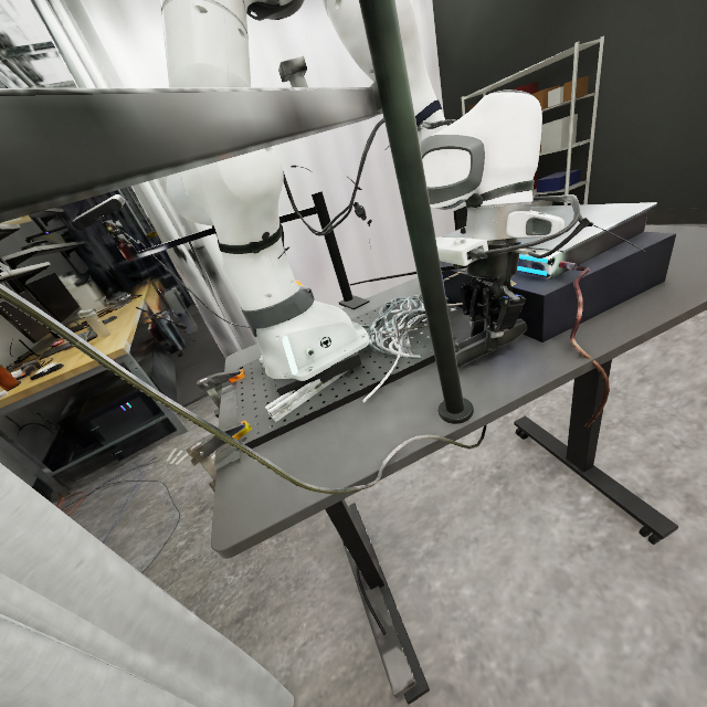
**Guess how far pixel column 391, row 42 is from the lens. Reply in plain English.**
I'd say 0.242 m.

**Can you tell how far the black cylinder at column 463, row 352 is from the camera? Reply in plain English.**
It's 0.526 m away.

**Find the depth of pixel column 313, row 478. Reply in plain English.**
Its depth is about 0.437 m.

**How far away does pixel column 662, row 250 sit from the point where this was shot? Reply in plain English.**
Approximately 0.551 m.

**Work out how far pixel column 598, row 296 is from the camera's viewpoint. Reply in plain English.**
Approximately 0.543 m.

